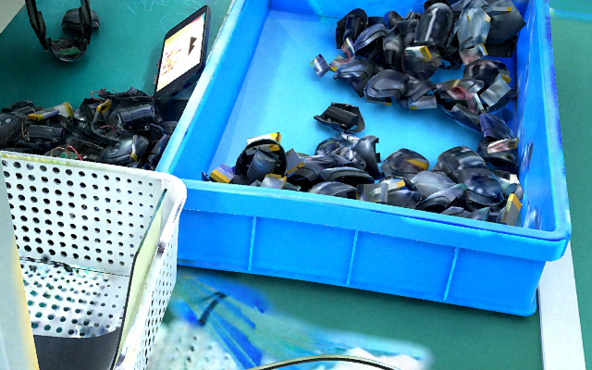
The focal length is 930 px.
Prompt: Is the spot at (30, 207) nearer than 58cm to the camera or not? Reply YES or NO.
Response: NO

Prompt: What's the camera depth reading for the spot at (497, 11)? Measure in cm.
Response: 122.5cm

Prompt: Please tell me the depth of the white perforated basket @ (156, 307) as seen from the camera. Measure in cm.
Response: 86.5cm

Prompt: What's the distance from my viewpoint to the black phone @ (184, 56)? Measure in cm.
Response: 119.9cm

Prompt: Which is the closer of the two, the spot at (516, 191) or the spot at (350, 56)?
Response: the spot at (516, 191)

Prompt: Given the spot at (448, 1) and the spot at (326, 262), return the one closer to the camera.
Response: the spot at (326, 262)

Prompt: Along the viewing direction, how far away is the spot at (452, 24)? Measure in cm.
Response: 123.5cm

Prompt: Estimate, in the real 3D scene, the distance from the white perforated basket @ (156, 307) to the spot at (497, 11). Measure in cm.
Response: 63.6cm

